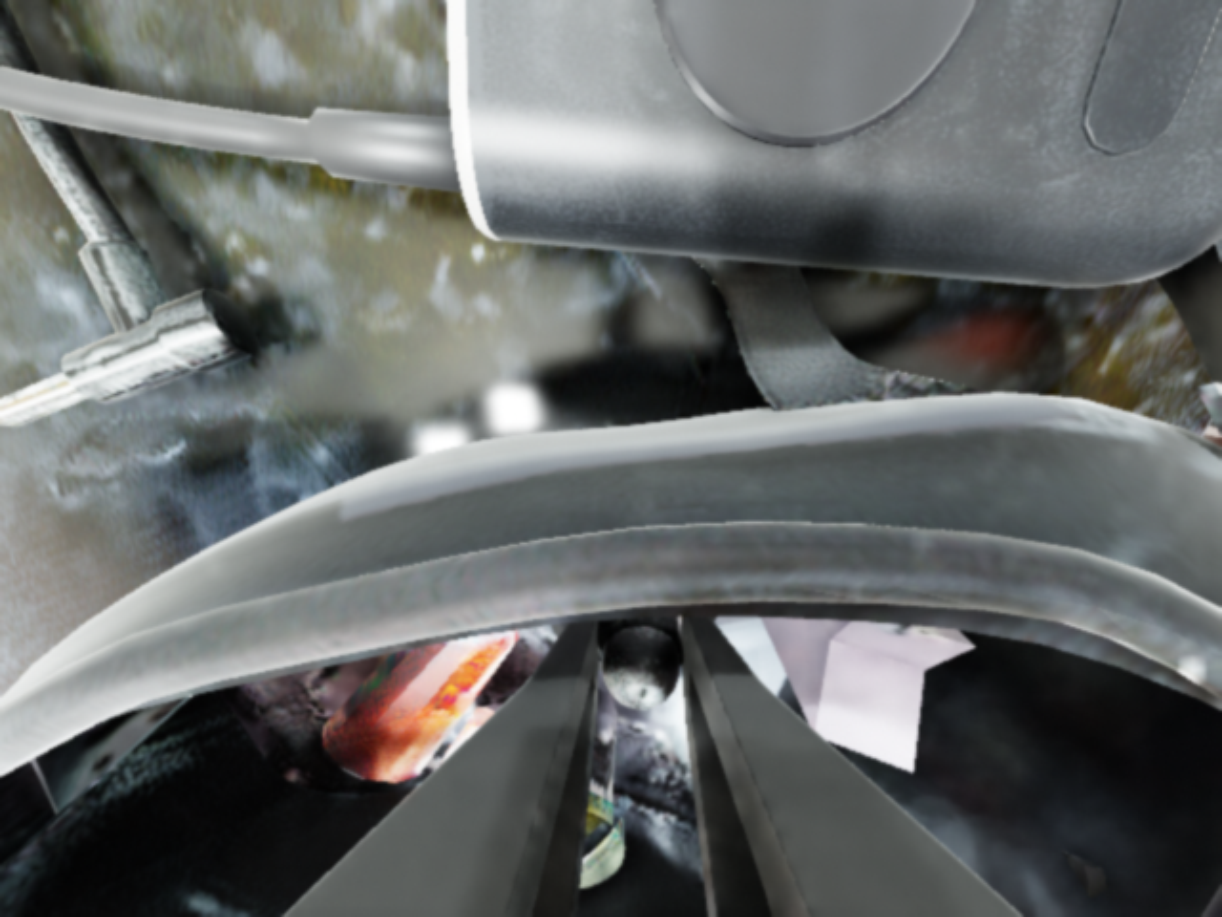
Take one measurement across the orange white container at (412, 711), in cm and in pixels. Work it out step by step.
Actual span ≈ 2.9 cm
Opposite edges: (367, 678), (446, 737)
Span in the image = √((446 - 367)² + (737 - 678)²) = 99 px
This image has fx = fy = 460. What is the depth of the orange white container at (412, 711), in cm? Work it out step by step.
Depth = focal length · actual span / span in the image = 460 · 2.9 / 99 = 13.5 cm
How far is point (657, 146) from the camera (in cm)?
7.4
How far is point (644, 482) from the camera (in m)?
0.064
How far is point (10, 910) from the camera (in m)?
0.073
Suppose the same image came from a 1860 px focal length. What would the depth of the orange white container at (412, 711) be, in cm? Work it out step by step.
Depth = focal length · actual span / span in the image = 1860 · 2.9 / 99 = 54.5 cm
